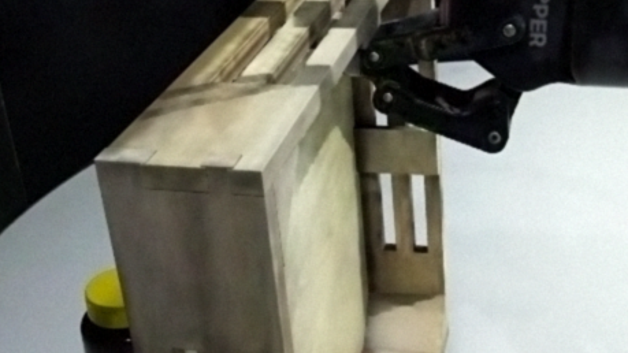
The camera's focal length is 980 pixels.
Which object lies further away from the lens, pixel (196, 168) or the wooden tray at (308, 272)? The wooden tray at (308, 272).
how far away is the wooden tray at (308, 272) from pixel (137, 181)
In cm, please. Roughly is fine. 23 cm.
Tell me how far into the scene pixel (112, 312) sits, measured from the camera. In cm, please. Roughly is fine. 53 cm.
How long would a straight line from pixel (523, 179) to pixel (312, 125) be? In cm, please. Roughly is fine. 39 cm.
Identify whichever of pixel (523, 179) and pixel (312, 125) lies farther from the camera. Pixel (523, 179).
